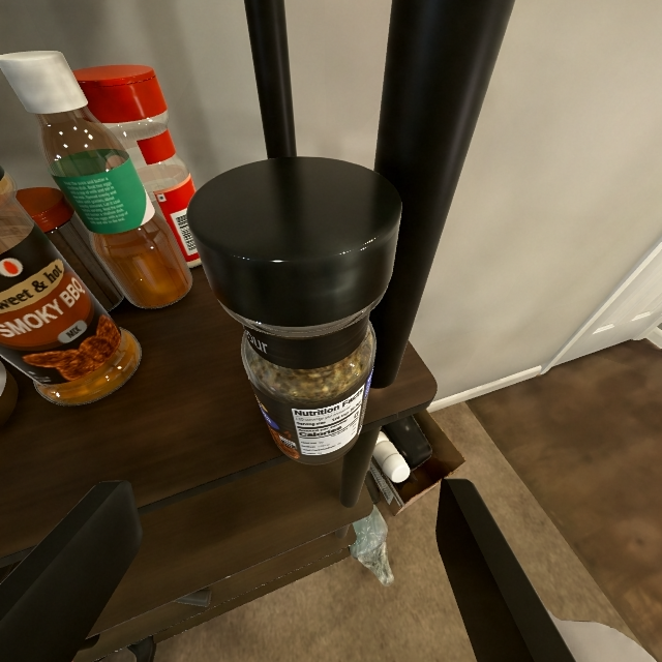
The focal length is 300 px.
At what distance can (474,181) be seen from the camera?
56.9 centimetres

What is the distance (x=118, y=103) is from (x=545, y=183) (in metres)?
0.761

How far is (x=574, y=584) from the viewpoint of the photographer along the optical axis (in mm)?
961

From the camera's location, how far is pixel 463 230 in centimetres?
65.0

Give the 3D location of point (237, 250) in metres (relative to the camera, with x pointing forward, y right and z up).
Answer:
(0.058, -0.018, 0.016)

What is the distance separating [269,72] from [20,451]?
0.304 meters

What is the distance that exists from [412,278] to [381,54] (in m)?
0.425

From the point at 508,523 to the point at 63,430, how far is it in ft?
4.451

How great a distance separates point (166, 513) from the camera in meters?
0.442

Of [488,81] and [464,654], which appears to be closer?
[488,81]

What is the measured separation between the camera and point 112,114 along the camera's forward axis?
17.5 cm

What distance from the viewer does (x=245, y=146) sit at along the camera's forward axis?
405 millimetres

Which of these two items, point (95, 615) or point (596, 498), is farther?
point (596, 498)

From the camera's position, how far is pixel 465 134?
86mm

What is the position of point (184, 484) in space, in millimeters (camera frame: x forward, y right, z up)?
(151, -74, -78)

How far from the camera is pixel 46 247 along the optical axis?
0.136 m

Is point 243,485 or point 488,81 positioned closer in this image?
point 488,81

